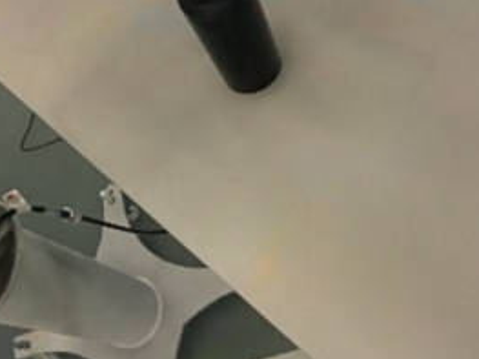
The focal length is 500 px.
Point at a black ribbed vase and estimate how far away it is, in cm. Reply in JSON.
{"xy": [206, 2], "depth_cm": 59.0}
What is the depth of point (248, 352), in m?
1.34
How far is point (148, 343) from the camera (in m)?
1.31
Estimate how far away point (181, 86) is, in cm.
80.8
